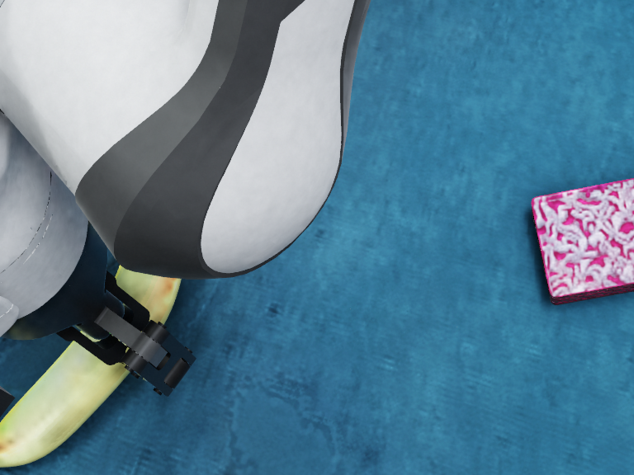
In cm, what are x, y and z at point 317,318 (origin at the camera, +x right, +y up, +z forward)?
(0.0, -4.5, 75.0)

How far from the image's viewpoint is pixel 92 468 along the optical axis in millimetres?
744

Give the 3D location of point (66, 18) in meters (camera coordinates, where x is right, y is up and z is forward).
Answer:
(-0.084, 0.074, 0.451)

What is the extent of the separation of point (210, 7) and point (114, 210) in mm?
78

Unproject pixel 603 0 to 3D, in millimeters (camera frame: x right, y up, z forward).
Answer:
(167, 138, 785)

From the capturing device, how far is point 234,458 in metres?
0.732

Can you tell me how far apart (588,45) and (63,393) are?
35.7cm

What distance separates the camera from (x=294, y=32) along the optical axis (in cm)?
41.5

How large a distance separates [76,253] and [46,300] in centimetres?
2.4

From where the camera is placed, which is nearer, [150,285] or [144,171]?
[144,171]

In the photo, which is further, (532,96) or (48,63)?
(532,96)

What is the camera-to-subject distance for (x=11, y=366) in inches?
30.46

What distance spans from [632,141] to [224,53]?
0.399m

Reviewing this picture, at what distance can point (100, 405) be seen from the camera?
2.456 ft

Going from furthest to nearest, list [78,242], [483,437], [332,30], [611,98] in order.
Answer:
[611,98] > [483,437] > [78,242] > [332,30]

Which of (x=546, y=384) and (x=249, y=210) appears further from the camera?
(x=546, y=384)

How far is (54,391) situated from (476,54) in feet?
1.015

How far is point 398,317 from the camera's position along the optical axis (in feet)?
2.435

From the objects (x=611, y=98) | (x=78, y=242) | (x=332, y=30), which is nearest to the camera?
(x=332, y=30)

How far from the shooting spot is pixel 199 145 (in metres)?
0.425

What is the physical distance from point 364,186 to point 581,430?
18.4 cm

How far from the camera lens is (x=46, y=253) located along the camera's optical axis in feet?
1.809

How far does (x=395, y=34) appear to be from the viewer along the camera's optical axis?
80.1cm
